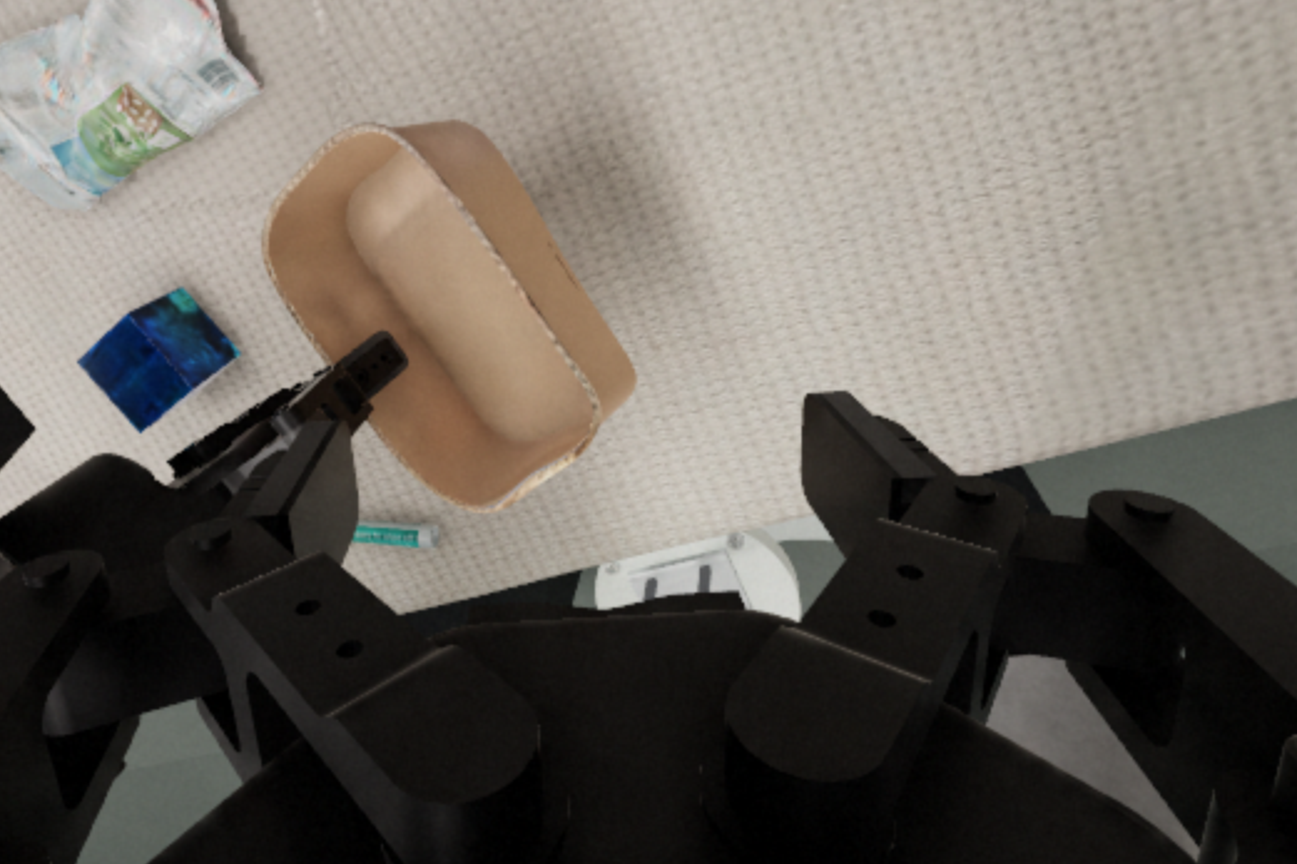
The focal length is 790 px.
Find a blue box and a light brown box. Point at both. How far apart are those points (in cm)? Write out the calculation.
Blue box: pixel (153, 379), depth ≈ 51.0 cm
Light brown box: pixel (509, 362), depth ≈ 38.2 cm
Offset in the image plane ≈ 23.6 cm
Depth offset = 51.0 − 38.2 = 12.8 cm
Distance = √(offset in the image plane² + depth offset²) = √(23.6² + 12.8²) = 26.8 cm
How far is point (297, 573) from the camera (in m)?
0.086
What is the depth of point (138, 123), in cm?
47.8
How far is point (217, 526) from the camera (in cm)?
10.4
